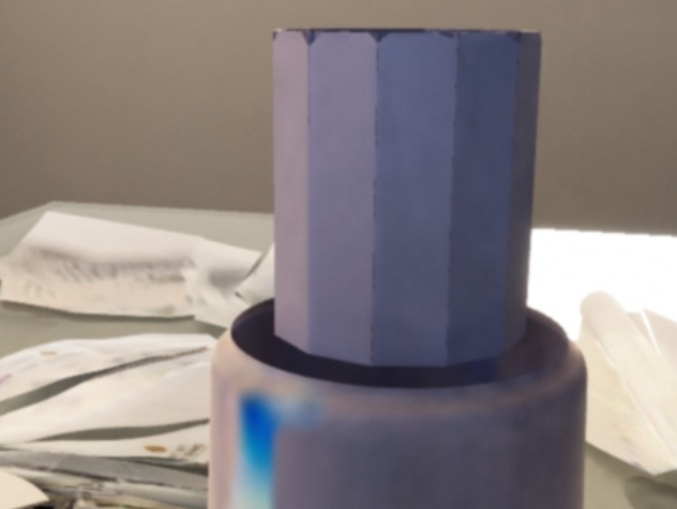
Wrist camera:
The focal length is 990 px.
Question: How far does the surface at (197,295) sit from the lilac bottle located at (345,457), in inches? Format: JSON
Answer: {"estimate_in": 26.7}

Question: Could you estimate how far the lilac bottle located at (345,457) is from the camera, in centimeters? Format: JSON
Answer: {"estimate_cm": 15.2}

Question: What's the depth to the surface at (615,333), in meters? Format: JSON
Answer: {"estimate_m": 0.649}

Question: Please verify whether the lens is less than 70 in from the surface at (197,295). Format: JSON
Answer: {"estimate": true}

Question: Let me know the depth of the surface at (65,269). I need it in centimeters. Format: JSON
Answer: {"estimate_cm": 91.9}

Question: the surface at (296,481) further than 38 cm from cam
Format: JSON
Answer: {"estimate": false}

